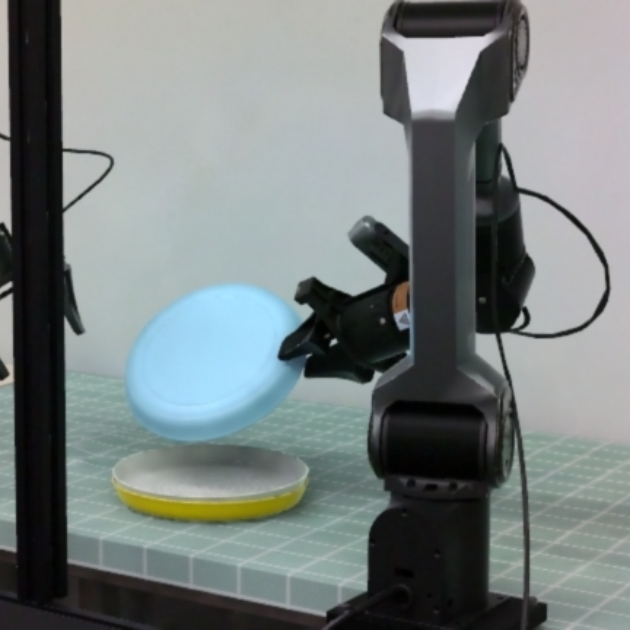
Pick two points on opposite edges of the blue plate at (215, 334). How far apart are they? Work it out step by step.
True size ≈ 18.0 cm
Opposite edges: (128, 404), (301, 318)
Apparent size = √((301 − 128)² + (404 − 318)²) = 193 px
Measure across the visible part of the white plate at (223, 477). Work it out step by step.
True size ≈ 18.4 cm
Opposite edges: (112, 473), (307, 473)
Apparent size = 307 − 112 = 195 px
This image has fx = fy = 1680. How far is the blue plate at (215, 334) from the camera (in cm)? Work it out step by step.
Depth = focal length × true size / apparent size = 1680 × 18.0 / 193 = 156.7 cm
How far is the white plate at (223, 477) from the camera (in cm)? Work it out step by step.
Depth = focal length × true size / apparent size = 1680 × 18.4 / 195 = 158.5 cm
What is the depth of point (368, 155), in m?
1.950
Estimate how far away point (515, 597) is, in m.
1.291
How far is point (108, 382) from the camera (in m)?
2.161
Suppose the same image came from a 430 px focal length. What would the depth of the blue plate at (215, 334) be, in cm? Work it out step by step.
Depth = focal length × true size / apparent size = 430 × 18.0 / 193 = 40.1 cm
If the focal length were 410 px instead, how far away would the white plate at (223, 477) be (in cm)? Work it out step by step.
Depth = focal length × true size / apparent size = 410 × 18.4 / 195 = 38.7 cm
